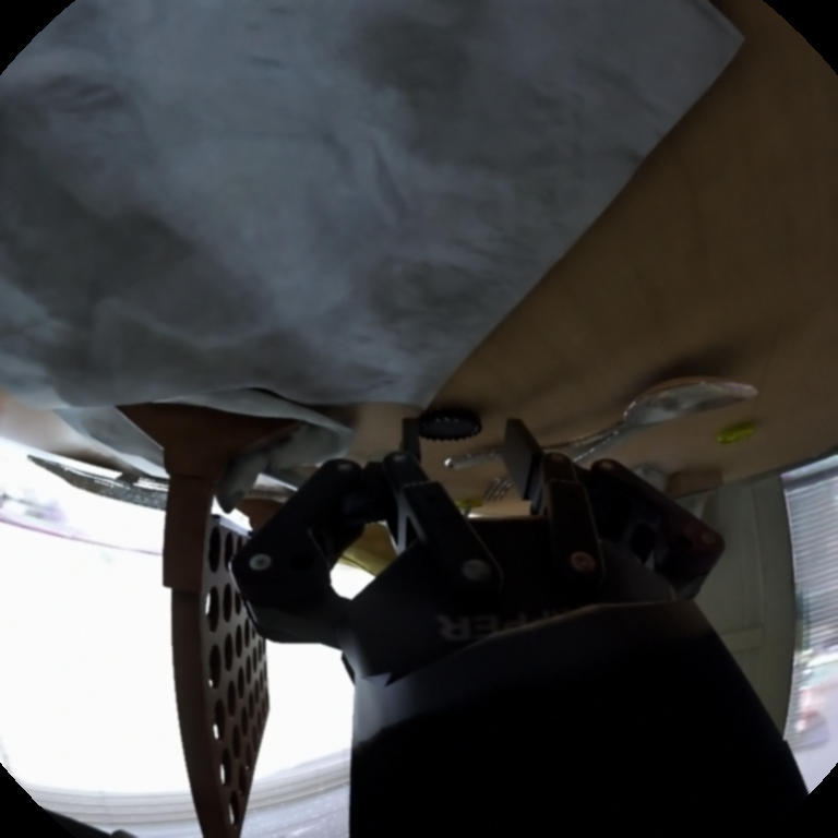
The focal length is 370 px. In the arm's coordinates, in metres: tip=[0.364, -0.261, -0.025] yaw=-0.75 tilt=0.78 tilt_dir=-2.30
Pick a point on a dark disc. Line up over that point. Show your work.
Dark disc: pixel (464, 425)
Going straight down, the gripper lands at: (459, 423)
Gap right in the picture ≈ 0.002 m
Gap up in the picture ≈ -0.001 m
Picture right, in the arm's axes = (cos(yaw), sin(yaw)) = (cos(-0.75), sin(-0.75)) = (0.732, -0.682)
Picture up, in the arm's axes = (-sin(yaw), cos(yaw)) = (0.682, 0.732)
Move = gap right · picture right + gap up · picture up = 0.002 · (0.732, -0.682) + (-0.001) · (0.682, 0.732) = (0.001, -0.002) m
Goal = tip + move = (0.364, -0.261) + (0.001, -0.002) = (0.365, -0.263) m
Distance to move = √(0.001² + (-0.002)²) = 0.002 m
Already lined up (within 0.02 m)? 0.002 < 0.02, so yes
